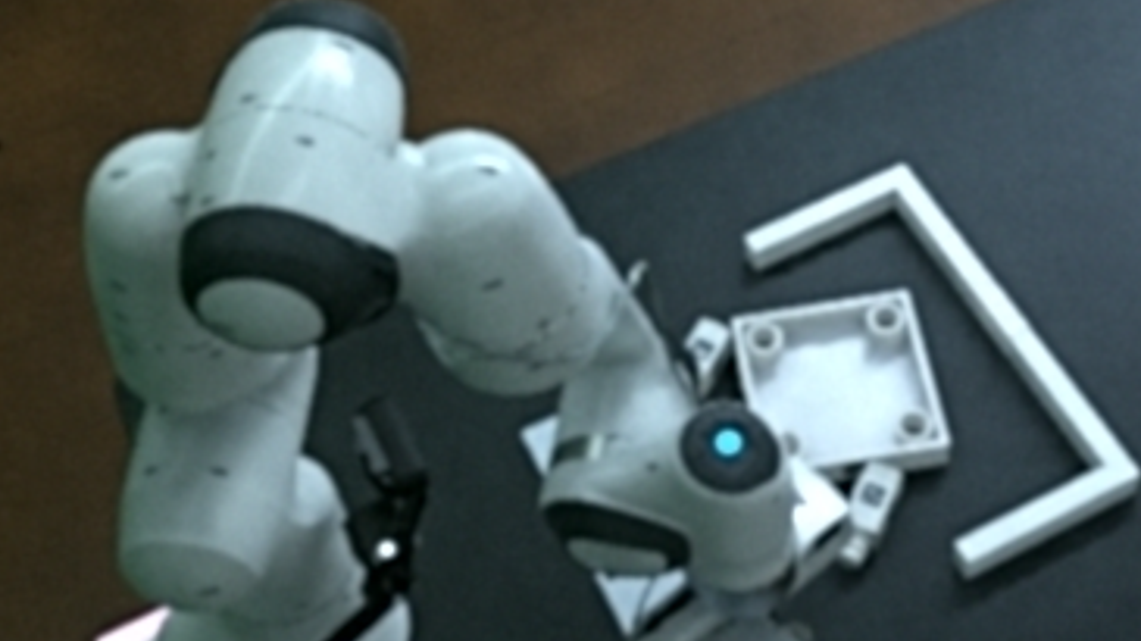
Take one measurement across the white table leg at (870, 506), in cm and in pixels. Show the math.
Actual size ≈ 9.2 cm
Endpoints: (846, 565), (887, 468)
Size in the image = √((887 − 846)² + (565 − 468)²) = 105 px
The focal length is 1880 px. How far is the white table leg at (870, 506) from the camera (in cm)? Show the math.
Depth = focal length × actual size / size in the image = 1880 × 9.2 / 105 = 164.7 cm
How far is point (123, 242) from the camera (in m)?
1.083
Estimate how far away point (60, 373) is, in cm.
267.4
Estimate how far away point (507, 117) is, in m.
2.914
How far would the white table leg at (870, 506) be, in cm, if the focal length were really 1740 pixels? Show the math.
Depth = focal length × actual size / size in the image = 1740 × 9.2 / 105 = 152.5 cm
